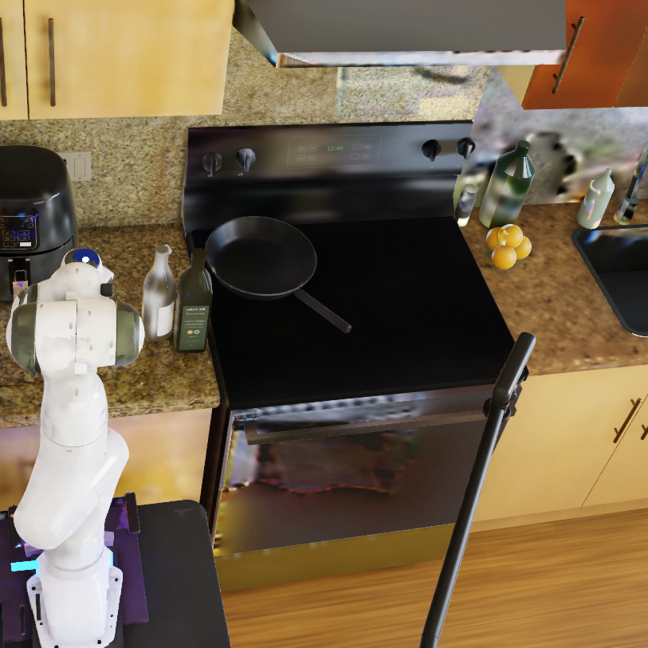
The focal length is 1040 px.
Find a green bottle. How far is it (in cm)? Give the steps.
Pixel: (511, 193)
Edges: (490, 178), (527, 191)
Size in the image = √((527 − 490)² + (191 − 178)²) = 39 px
True size ≈ 10.9 cm
Depth = focal length × true size / size in the image = 1040 × 10.9 / 39 = 290.7 cm
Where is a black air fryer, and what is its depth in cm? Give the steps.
Pixel: (9, 184)
Edges: (17, 145), (19, 254)
Size in the image = √((19 − 17)² + (254 − 145)²) = 109 px
True size ≈ 26.4 cm
Depth = focal length × true size / size in the image = 1040 × 26.4 / 109 = 251.9 cm
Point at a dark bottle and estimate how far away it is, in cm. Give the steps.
Pixel: (194, 280)
Edges: (176, 306), (211, 309)
Size in the image = √((211 − 176)² + (309 − 306)²) = 35 px
True size ≈ 8.1 cm
Depth = focal length × true size / size in the image = 1040 × 8.1 / 35 = 240.7 cm
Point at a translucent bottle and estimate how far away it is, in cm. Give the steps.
Pixel: (162, 292)
Edges: (142, 297), (174, 300)
Size in the image = √((174 − 142)² + (300 − 297)²) = 32 px
True size ≈ 7.4 cm
Depth = focal length × true size / size in the image = 1040 × 7.4 / 32 = 240.5 cm
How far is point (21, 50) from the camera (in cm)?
202.3
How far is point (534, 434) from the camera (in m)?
2.919
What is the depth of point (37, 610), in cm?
197.5
